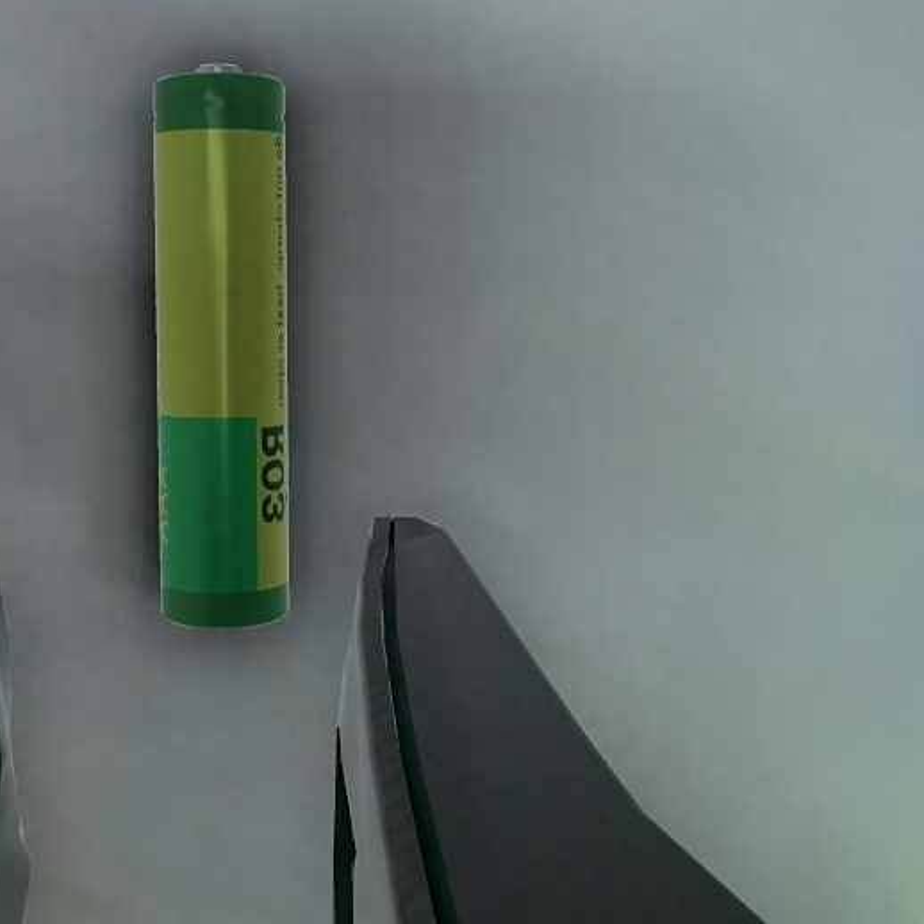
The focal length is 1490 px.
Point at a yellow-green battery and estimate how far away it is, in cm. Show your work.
Pixel: (247, 523)
Edge pixels: (218, 64), (224, 627)
Size in the image = √((224 − 218)² + (627 − 64)²) = 563 px
Actual size ≈ 4.3 cm
Distance = focal length × actual size ÷ size in the image = 1490 × 4.3 ÷ 563 = 11.4 cm
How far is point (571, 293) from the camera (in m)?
0.12
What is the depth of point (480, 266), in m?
0.12
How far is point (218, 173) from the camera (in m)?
0.11
